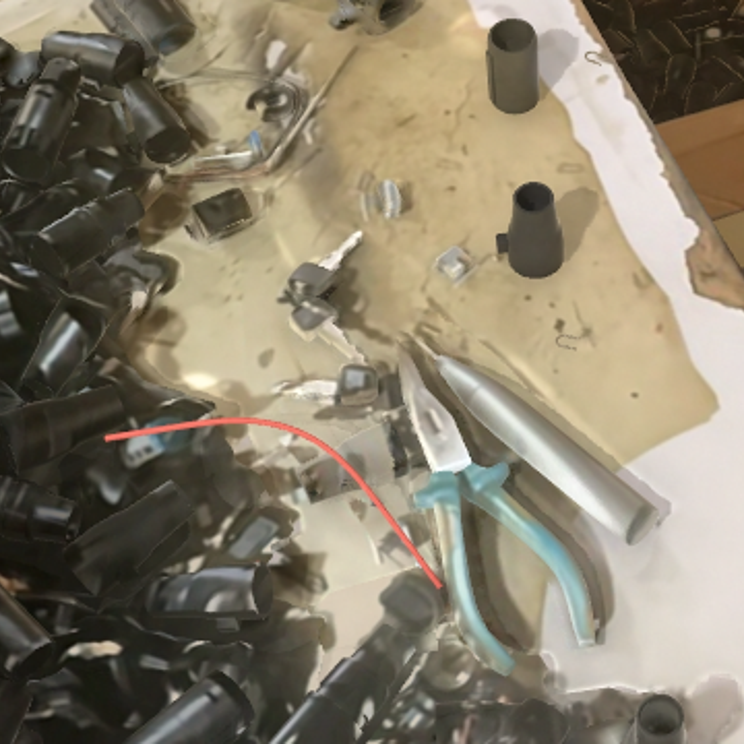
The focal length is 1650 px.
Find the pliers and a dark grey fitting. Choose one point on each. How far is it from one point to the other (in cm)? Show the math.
Pliers: pixel (480, 484), depth ≈ 67.3 cm
Dark grey fitting: pixel (544, 246), depth ≈ 72.6 cm
Difference in the image plane ≈ 10.4 cm
Depth difference = 72.6 - 67.3 = 5.3 cm
Distance = √(difference in the image plane² + depth difference²) = √(10.4² + 5.3²) = 11.7 cm
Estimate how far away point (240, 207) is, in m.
0.75
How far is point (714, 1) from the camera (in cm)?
143.0
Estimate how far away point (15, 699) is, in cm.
57.0
